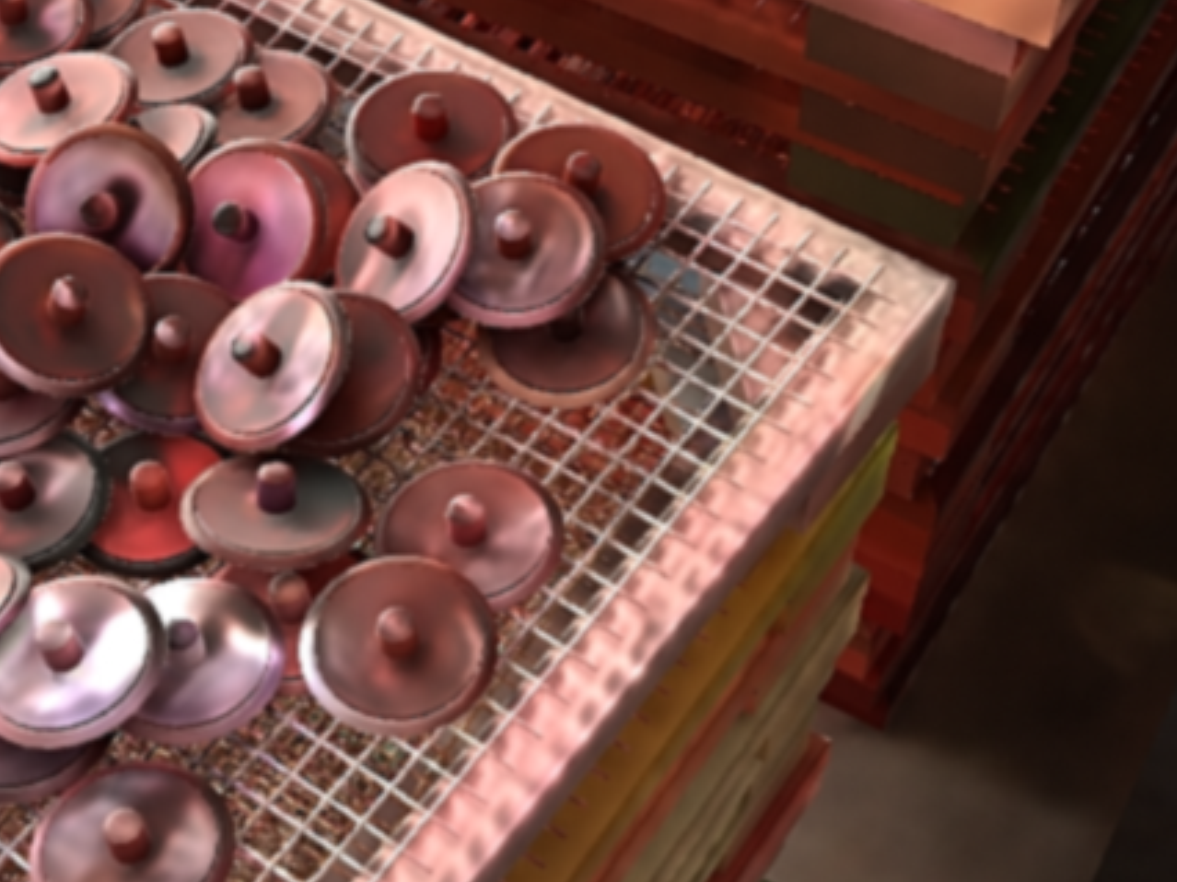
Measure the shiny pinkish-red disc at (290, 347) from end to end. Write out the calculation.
Actual span ≈ 7.1 cm
Endpoints: (207, 431), (339, 298)
Apparent span = √((339 - 207)² + (431 - 298)²) = 187 px
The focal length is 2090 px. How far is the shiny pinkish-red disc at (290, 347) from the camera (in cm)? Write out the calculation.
Depth = focal length × actual span / apparent span = 2090 × 7.1 / 187 = 79.4 cm
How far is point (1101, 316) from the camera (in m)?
1.601
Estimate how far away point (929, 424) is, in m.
1.181
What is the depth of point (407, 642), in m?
0.725
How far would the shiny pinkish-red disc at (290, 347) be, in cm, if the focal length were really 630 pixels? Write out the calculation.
Depth = focal length × actual span / apparent span = 630 × 7.1 / 187 = 23.9 cm
